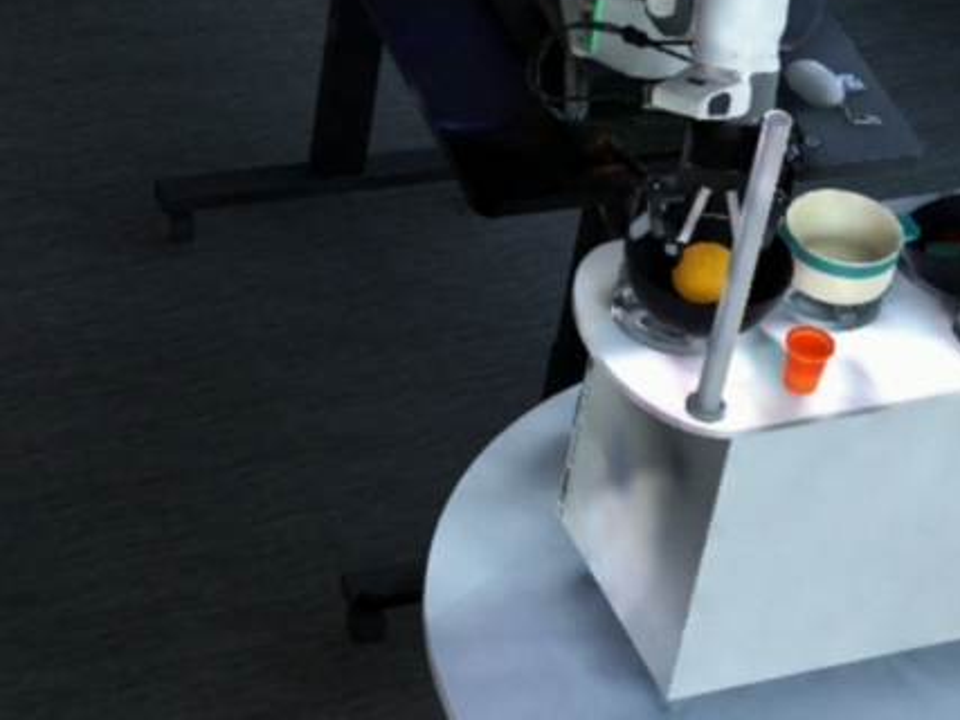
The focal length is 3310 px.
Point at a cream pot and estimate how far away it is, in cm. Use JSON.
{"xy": [839, 235], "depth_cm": 345.7}
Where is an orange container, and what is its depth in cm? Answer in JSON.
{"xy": [803, 345], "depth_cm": 330.1}
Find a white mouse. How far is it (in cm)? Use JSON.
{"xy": [821, 77], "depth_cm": 421.8}
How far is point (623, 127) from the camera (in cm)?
410.2
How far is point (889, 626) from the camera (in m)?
3.552
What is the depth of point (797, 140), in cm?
414.3
